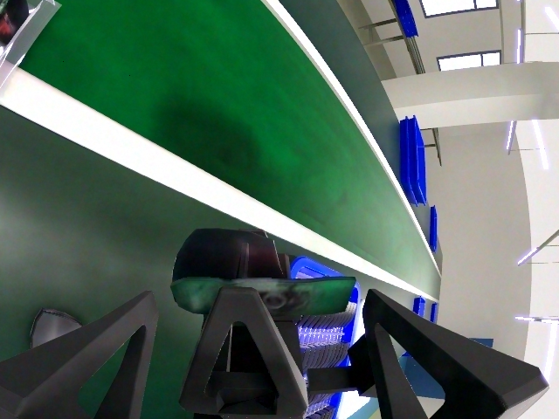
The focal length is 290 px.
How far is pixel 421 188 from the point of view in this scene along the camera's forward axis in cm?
157.0

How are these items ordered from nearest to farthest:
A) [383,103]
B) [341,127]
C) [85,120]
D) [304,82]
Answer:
[85,120], [304,82], [341,127], [383,103]

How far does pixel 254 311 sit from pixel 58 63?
0.970 feet

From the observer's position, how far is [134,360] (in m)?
0.087

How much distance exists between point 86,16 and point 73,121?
0.131 meters

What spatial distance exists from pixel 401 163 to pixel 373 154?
48.8 cm

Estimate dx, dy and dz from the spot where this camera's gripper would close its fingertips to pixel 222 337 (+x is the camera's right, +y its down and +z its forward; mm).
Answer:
(-16, 16, 0)

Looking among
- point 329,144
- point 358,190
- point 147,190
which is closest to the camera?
point 147,190

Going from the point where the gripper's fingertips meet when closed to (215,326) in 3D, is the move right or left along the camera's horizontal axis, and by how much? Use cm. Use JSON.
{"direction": "left", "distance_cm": 1.9}

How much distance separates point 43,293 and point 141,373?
191 millimetres

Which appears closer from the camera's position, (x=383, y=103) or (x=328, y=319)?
(x=328, y=319)

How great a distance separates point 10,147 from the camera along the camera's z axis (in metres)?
0.166

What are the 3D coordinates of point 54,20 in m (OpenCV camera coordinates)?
(-0.234, -0.196, 0.183)

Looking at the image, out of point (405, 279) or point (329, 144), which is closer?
point (329, 144)

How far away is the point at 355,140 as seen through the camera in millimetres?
833

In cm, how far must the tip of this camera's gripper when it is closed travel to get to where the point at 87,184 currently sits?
22.5

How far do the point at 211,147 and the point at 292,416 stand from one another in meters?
0.332

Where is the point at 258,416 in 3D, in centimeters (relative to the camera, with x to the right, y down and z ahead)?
(-1.1, 10.6, 11.8)

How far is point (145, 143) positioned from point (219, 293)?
0.240 meters

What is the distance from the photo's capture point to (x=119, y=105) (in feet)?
0.858

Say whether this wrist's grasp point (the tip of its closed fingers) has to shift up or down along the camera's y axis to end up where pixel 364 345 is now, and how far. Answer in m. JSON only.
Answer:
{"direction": "down", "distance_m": 0.058}

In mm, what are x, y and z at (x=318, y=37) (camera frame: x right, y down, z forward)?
(103, -459, 659)

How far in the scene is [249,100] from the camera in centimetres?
43.9

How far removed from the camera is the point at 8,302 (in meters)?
0.158

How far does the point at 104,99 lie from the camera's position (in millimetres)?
246

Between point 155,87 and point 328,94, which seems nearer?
point 155,87

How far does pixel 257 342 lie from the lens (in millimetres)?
113
